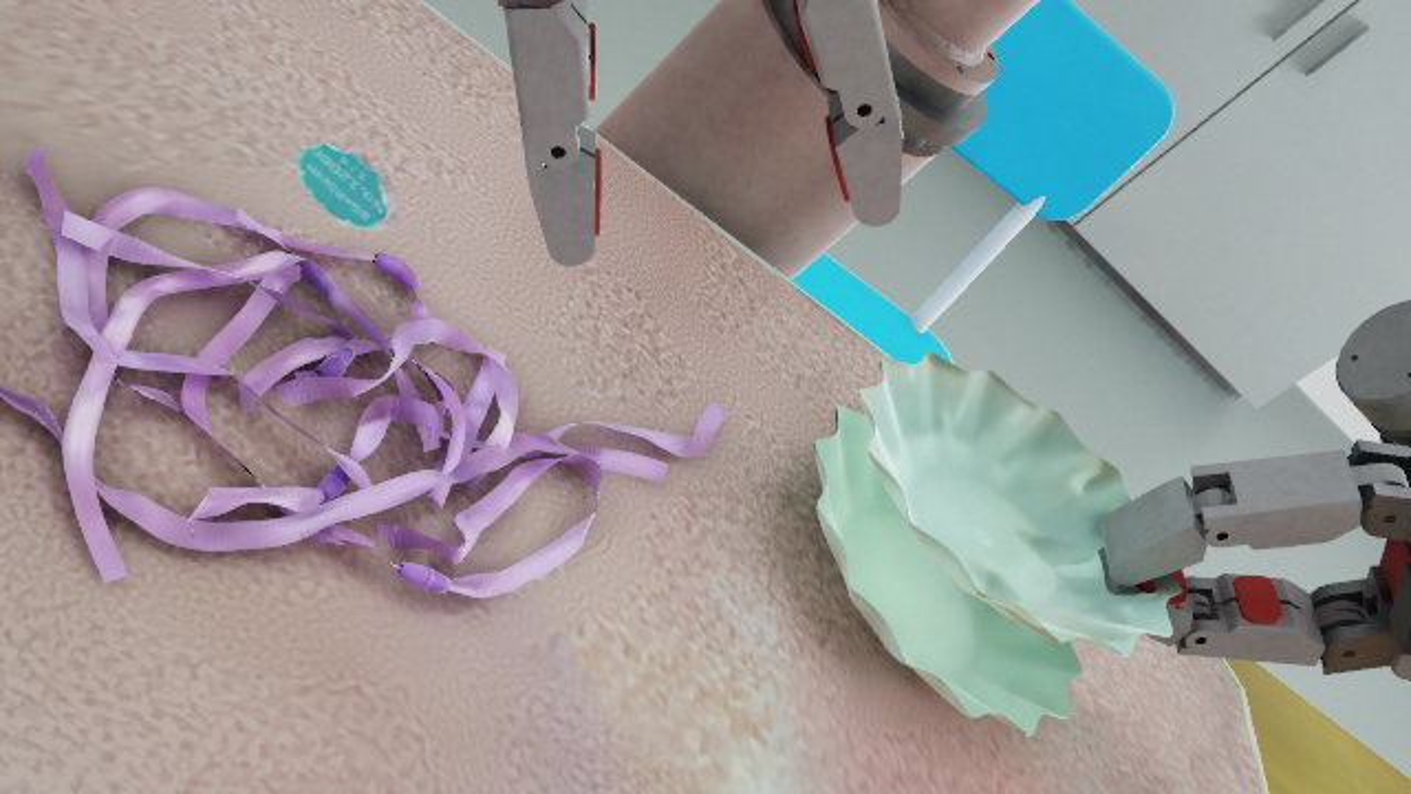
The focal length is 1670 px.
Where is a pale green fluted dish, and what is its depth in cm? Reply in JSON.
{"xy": [999, 481], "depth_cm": 88.4}
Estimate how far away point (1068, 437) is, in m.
0.898
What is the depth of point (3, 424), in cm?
55.1
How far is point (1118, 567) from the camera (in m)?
0.826
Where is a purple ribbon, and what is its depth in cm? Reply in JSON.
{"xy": [124, 212], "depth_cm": 63.3}
